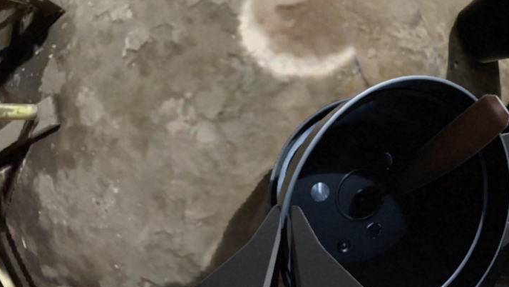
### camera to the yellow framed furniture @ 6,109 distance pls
It's 0.206 m away.

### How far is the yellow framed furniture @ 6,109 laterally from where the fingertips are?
My estimate is 0.432 m to the left.

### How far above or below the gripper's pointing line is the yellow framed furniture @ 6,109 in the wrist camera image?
Offset is 0.016 m up.

